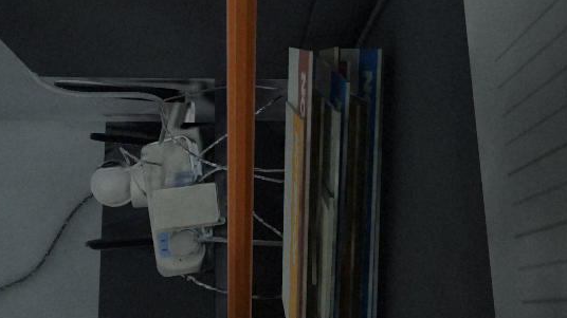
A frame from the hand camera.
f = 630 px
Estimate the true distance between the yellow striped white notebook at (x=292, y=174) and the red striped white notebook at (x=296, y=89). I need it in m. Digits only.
0.073

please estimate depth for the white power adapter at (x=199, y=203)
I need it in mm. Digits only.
763

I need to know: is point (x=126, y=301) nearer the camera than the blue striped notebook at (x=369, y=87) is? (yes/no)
No.

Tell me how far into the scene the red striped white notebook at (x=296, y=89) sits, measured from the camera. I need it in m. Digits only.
0.535

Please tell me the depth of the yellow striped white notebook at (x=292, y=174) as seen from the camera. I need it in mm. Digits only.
530

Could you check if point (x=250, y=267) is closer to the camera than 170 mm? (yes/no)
Yes.

